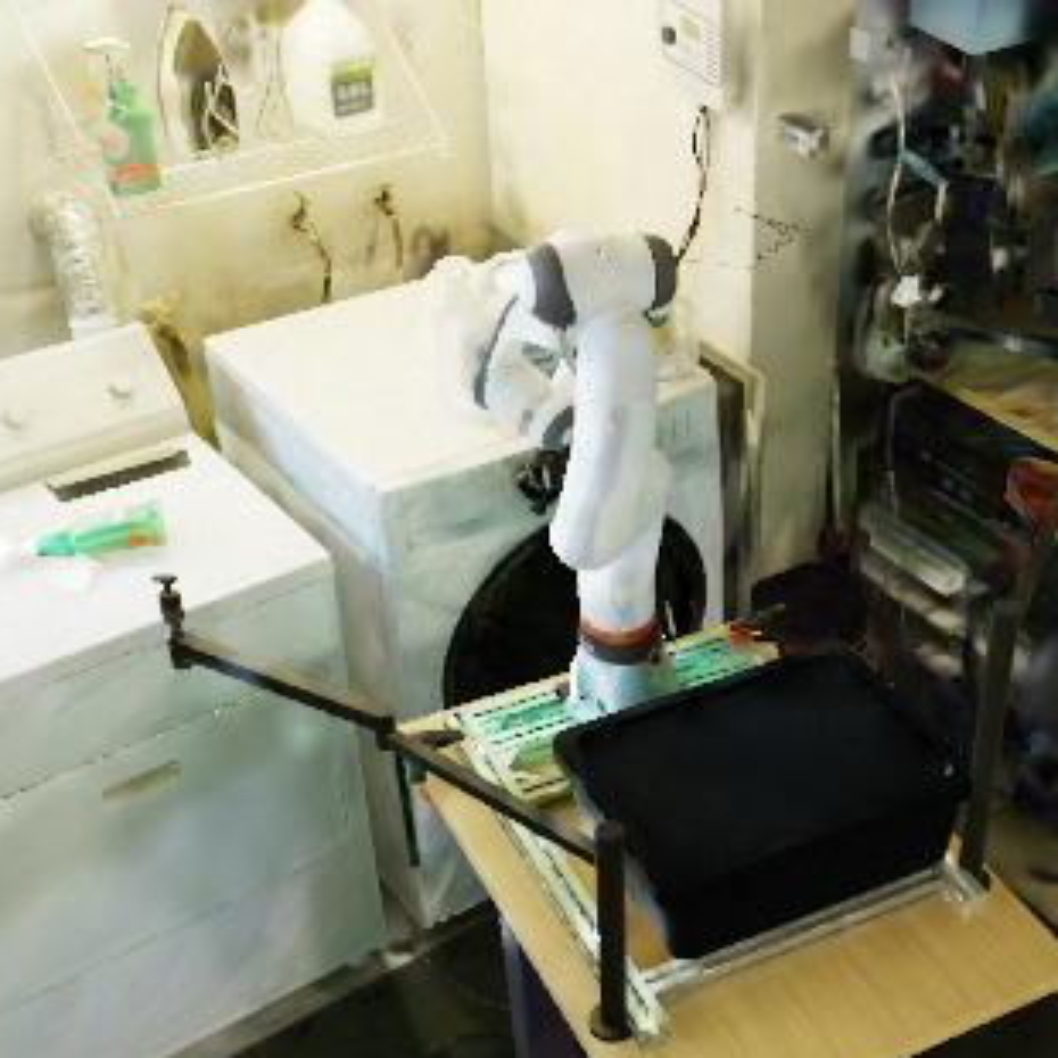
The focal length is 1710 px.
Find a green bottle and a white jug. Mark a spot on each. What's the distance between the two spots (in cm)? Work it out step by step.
Green bottle: pixel (127, 175), depth ≈ 295.0 cm
White jug: pixel (325, 73), depth ≈ 315.2 cm
Gap in the image plane ≈ 37.4 cm
Depth gap = 315.2 − 295.0 = 20.2 cm
Total distance = √(gap in the image plane² + depth gap²) = √(37.4² + 20.2²) = 42.5 cm
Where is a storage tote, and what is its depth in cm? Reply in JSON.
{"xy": [725, 807], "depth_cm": 220.9}
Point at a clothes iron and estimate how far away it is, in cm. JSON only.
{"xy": [189, 83], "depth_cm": 304.1}
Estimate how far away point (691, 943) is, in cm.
215.0
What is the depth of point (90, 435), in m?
2.921
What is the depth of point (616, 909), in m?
2.002
